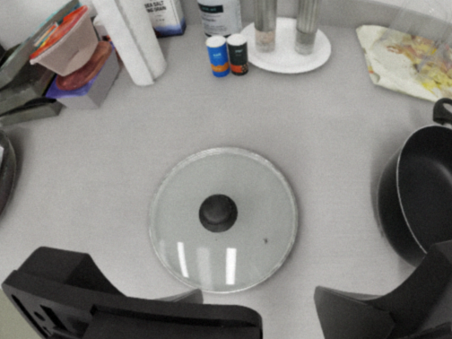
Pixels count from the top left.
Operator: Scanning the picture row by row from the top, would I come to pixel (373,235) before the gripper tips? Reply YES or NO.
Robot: YES.
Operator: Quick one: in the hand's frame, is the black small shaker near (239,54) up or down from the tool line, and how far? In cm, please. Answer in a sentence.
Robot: The up/down move of the end effector in its own frame that lines it up with the black small shaker near (239,54) is 16.4 cm up.
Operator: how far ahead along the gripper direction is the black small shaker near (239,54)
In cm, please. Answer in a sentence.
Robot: The forward distance from the fingertips along the tool axis to the black small shaker near (239,54) is 41.8 cm.
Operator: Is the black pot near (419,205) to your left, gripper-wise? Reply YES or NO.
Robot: NO
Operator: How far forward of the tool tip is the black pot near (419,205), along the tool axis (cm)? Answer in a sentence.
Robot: The forward distance from the fingertips along the tool axis to the black pot near (419,205) is 23.3 cm.
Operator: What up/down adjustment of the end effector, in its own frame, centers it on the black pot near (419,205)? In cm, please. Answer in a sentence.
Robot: The TCP, moving up or down in the gripper's frame to center on the black pot near (419,205), needs to go 7.9 cm down.
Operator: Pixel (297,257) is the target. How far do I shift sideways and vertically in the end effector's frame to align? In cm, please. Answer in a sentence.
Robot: The sideways and vertical offset from the gripper's axis to pixel (297,257) is 6.9 cm right and 14.1 cm down.
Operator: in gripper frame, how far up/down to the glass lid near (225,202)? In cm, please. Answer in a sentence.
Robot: The up/down offset of the glass lid near (225,202) from the tool axis, in the tool frame, is 5.0 cm down.
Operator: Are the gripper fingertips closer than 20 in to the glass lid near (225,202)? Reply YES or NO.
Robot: YES
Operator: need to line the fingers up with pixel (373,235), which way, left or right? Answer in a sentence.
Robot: With respect to the fingers, pixel (373,235) is located on the right.
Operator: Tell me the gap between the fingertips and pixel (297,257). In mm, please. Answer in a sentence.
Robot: Right now, pixel (297,257) is 245 mm from the gripper tips.
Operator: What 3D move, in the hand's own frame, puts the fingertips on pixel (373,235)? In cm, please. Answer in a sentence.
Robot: Using the gripper's own axes, the move from the fingertips to pixel (373,235) is 20.4 cm right, 11.7 cm down and 20.6 cm forward.
